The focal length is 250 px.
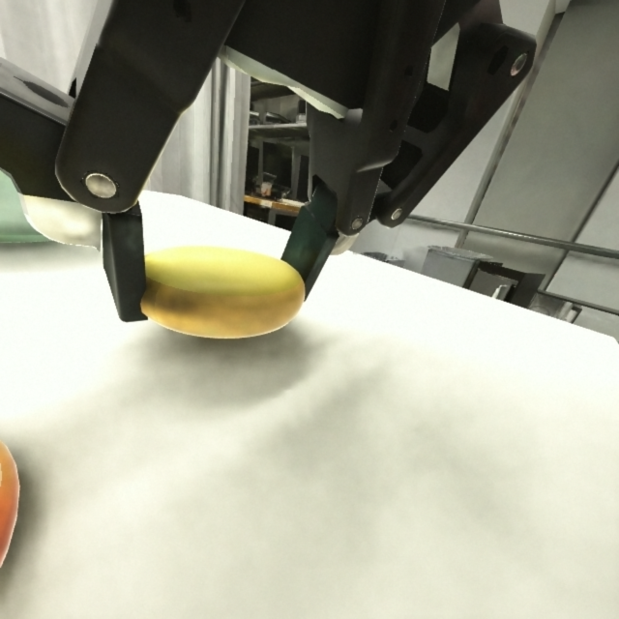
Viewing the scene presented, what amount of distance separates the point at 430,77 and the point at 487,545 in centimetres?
12.2

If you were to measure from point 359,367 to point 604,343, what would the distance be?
8.64 inches

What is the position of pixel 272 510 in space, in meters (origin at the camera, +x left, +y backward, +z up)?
(0.007, -0.049, -0.039)

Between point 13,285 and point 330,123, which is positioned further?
point 13,285

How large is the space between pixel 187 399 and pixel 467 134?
0.118 meters

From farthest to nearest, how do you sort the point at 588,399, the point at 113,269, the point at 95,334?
1. the point at 588,399
2. the point at 95,334
3. the point at 113,269

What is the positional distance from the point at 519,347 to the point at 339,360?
12.3 centimetres

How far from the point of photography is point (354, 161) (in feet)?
0.221

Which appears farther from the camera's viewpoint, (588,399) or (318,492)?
(588,399)

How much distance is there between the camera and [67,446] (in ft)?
0.172

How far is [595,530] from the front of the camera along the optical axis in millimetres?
57

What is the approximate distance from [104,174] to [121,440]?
0.180 feet

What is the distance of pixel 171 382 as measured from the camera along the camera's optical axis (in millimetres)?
74

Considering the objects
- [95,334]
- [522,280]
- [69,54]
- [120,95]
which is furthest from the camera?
[522,280]

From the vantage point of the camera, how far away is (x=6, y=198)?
131 mm

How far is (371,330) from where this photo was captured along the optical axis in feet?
0.437

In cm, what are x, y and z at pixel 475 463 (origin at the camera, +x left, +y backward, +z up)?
(-4.5, -6.7, -4.2)

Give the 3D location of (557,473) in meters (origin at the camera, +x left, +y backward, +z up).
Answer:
(-0.069, -0.069, -0.046)

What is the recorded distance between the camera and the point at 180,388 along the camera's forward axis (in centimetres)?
7.3

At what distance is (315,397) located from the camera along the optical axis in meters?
0.079

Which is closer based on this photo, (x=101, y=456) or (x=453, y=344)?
(x=101, y=456)

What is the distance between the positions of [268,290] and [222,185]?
1374 millimetres

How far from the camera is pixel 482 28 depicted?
0.064 meters
